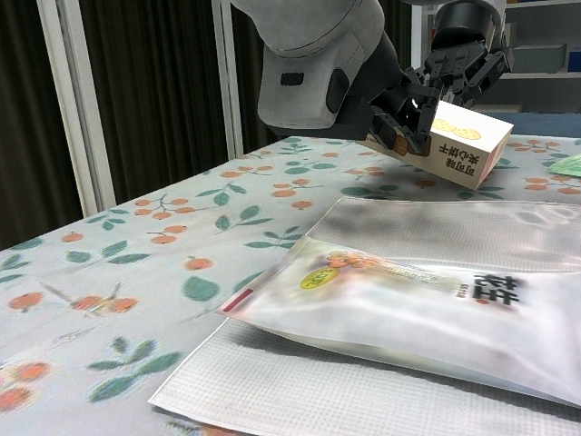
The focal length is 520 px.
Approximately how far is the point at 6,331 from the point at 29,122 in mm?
371

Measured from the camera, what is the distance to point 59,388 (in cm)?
28.7

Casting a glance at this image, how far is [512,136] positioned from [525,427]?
60.9 cm

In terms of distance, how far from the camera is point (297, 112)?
387 millimetres

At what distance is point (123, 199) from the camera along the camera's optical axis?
789 mm

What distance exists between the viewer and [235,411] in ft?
0.84

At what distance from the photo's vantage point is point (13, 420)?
26.5 cm

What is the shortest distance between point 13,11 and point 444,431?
25.12 inches

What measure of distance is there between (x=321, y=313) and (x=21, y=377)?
0.594 ft

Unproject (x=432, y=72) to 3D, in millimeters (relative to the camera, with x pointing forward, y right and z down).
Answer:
(678, 185, -190)

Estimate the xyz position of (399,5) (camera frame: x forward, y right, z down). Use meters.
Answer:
(1.333, 0.281, -0.544)

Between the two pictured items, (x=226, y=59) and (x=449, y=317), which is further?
(x=226, y=59)

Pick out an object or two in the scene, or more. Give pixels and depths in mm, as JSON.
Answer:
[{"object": "white snack bag", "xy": [528, 313], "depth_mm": 268}]

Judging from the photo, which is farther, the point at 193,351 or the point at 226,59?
the point at 226,59

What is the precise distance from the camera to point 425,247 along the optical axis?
16.52 inches

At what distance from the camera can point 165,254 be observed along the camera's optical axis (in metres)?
0.45

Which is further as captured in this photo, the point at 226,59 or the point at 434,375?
the point at 226,59

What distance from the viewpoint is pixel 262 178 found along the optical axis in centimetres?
66.4
